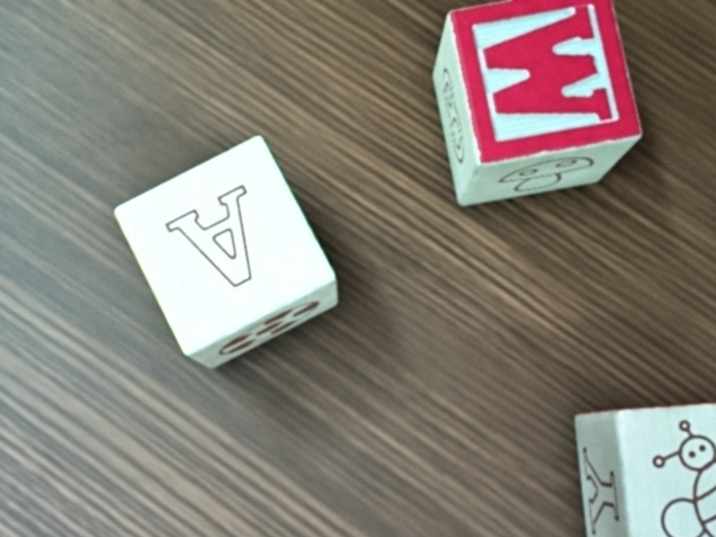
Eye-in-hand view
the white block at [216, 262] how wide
1.2 in
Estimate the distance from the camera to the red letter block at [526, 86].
6.6 in
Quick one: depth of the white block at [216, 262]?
6.5 in
